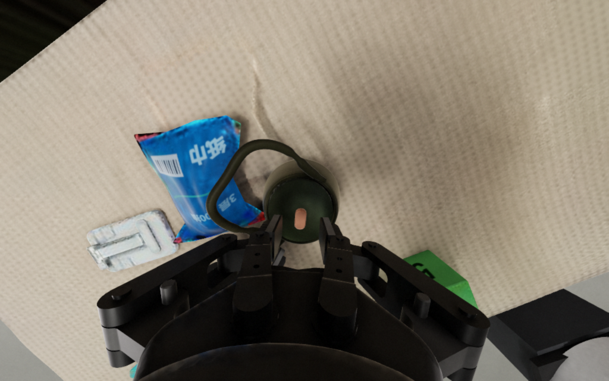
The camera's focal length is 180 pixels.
The forward distance from the fingertips along the gripper's axis to the light grey rectangular slab seen at (148, 238) is 8.3 centimeters.
The distance separating the dark green kettle seen at (308, 166) from the fingertips is 5.5 centimeters.
Relative to my fingers, the light grey rectangular slab seen at (148, 238) is on my left.
The forward distance from the fingertips along the gripper's axis to the surface at (71, 303) is 9.5 centimeters.
Aligning the TCP with the surface at (165, 69) requires a shift to the left.
Getting the TCP in line with the surface at (71, 303) takes 36.1 centimeters left and 16.8 centimeters down.
